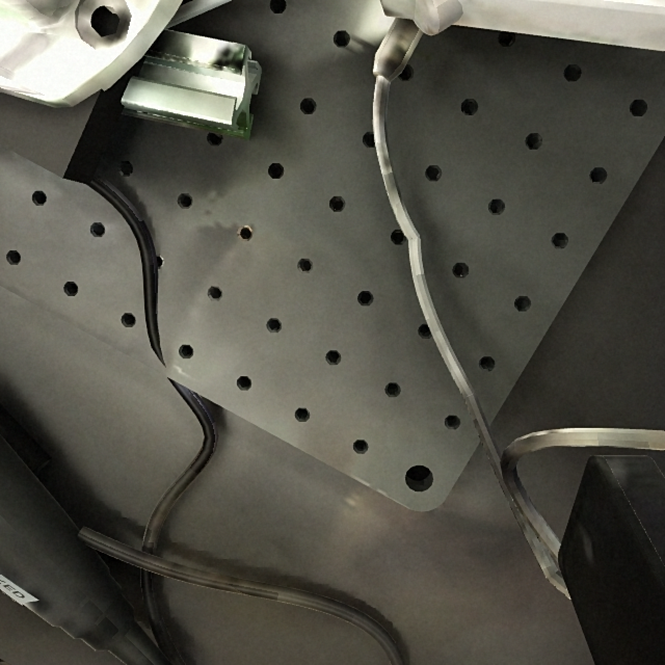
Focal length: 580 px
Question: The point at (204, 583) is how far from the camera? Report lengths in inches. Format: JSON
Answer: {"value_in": 9.3}

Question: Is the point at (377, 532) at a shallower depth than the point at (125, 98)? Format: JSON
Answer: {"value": false}

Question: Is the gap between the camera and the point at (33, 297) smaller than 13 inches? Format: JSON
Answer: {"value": true}

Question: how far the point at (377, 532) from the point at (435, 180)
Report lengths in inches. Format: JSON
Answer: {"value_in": 5.6}

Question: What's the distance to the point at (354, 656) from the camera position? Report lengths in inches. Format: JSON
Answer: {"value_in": 9.8}

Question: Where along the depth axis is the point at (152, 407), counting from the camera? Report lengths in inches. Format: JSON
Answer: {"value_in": 9.5}

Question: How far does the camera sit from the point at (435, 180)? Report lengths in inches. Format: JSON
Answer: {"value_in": 8.2}

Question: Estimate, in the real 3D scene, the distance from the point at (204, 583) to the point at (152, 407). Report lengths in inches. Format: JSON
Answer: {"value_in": 2.9}

